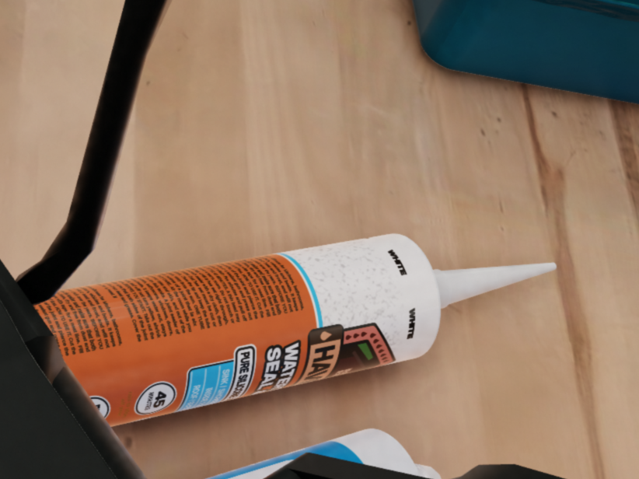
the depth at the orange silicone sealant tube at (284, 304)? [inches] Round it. 20
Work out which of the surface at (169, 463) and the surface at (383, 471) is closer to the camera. surface at (383, 471)
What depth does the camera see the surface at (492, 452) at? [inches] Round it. 22
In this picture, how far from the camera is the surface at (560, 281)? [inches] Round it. 24
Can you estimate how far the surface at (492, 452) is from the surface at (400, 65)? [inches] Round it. 8
